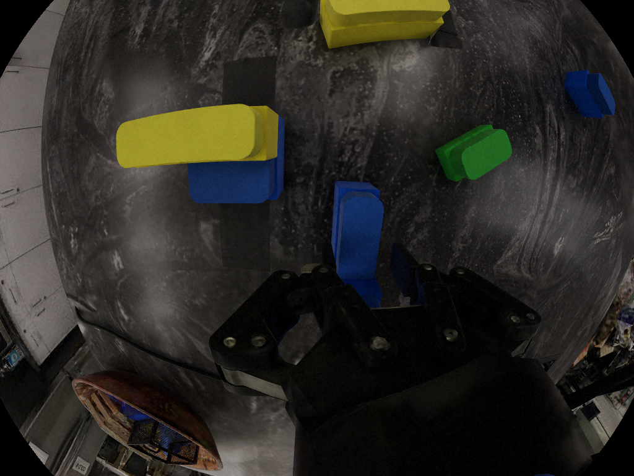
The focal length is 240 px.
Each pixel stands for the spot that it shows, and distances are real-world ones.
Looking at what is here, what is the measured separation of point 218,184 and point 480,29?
297 millimetres

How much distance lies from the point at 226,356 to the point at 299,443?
0.04 metres

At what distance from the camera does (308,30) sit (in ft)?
0.52

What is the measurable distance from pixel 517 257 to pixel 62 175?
0.62 metres

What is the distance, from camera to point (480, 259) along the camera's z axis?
0.24m

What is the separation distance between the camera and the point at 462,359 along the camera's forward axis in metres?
0.06

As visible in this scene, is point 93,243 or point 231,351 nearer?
point 231,351

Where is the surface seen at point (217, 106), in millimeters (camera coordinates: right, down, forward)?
(-49, -64, 101)

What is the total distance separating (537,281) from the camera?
25.7 cm

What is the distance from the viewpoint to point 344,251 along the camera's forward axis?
0.17 meters

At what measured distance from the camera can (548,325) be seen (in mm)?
298

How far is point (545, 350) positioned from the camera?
33.0cm

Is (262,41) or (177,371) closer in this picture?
(262,41)

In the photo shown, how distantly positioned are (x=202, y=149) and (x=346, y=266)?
123mm

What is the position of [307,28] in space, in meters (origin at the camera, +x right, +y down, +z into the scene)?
(-0.008, -0.183, 0.158)

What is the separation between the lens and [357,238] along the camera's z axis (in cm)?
16.8
